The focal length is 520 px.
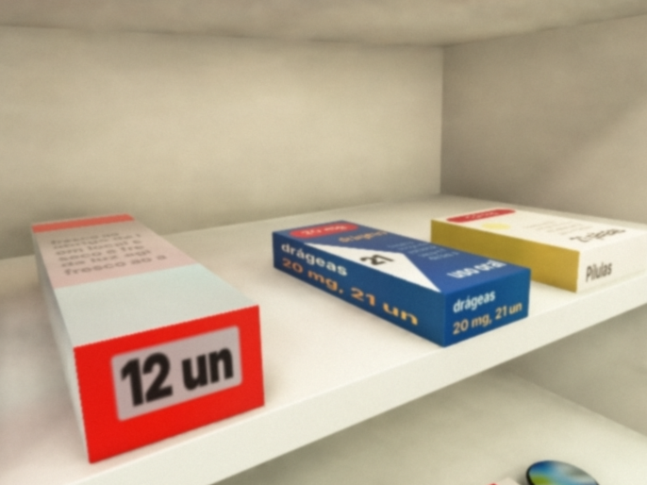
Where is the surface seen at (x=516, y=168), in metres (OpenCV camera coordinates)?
(0.151, -0.058, 0.412)

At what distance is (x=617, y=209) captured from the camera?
354mm

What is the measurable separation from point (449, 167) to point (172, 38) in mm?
262

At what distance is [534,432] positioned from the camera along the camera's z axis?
1.212 ft

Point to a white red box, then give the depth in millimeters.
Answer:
[133,357], 119 millimeters

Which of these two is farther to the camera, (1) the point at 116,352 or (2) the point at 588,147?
(2) the point at 588,147

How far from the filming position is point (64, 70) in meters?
0.294

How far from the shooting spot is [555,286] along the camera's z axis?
0.746ft

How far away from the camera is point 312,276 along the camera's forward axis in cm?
23.5

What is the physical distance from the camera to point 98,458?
11.9 centimetres

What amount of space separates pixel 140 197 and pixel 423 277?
217mm

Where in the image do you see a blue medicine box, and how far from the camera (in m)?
(397,274), 0.189 m

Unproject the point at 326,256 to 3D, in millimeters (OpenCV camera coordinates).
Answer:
(1, 6, 222)

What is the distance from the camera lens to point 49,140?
296 millimetres

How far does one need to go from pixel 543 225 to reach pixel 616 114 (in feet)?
0.449

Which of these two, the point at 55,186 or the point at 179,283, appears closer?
the point at 179,283

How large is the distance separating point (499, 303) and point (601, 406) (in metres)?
0.263

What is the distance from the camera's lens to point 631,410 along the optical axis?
369 mm

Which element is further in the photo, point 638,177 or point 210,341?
point 638,177
